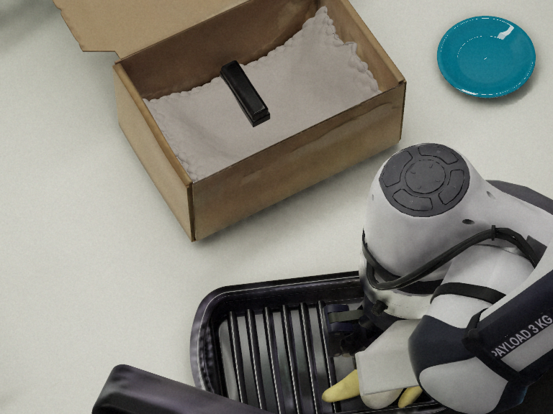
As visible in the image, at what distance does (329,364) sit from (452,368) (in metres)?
0.388

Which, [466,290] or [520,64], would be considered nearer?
[466,290]

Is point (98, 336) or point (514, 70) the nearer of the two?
point (98, 336)

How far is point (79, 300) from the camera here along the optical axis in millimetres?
2021

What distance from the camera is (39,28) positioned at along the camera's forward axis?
2162 mm

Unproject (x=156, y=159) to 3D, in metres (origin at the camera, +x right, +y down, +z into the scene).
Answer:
(-0.114, -0.046, 2.009)

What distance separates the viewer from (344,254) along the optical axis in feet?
6.720

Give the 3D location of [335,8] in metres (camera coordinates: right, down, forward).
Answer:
(0.058, -0.195, 2.075)

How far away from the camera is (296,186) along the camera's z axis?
2.053 m

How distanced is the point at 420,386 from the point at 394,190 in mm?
156

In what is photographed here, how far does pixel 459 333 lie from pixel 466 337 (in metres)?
0.017

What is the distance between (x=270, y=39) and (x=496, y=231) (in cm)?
56.2

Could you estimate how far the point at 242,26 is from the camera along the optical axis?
81.88 inches

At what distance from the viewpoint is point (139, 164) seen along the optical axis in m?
2.090

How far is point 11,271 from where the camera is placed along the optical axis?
2.034 m

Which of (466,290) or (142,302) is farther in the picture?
(142,302)

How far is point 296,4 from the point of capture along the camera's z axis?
210.1 centimetres
